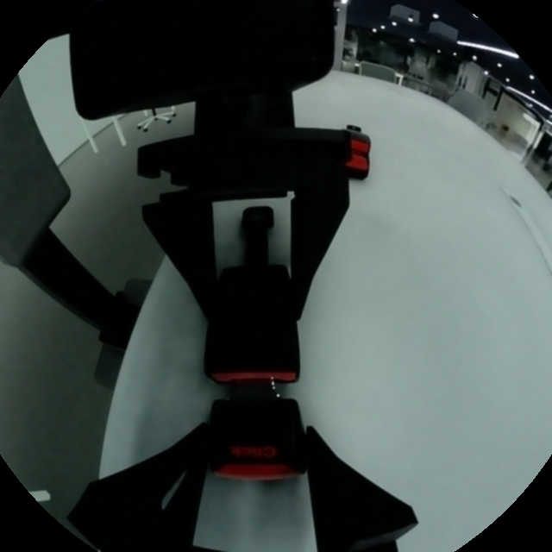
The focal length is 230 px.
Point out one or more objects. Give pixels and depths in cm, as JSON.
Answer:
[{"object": "black buckle extender", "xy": [254, 416], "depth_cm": 9.6}, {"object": "black seat belt buckle", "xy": [246, 339], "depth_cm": 11.0}]

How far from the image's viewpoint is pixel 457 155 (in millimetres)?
363

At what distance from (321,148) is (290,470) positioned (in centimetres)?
15.6

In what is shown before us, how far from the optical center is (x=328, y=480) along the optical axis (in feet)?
0.176

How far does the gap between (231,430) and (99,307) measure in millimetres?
610

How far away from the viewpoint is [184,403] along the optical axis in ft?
0.407

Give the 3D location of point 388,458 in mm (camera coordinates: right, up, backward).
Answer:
(74, -119, -101)

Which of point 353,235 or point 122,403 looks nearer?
point 122,403

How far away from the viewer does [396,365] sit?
0.137m

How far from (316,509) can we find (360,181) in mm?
309

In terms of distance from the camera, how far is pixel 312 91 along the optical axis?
0.576 meters

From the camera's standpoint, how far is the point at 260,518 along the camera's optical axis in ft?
0.267

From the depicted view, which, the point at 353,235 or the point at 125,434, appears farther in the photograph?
the point at 353,235

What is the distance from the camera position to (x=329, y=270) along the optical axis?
7.12 inches

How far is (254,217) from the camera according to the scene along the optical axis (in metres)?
0.215

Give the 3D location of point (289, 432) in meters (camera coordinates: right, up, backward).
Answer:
(0.006, -0.074, -0.090)

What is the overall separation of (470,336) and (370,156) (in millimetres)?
287

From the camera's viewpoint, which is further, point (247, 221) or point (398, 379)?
point (247, 221)
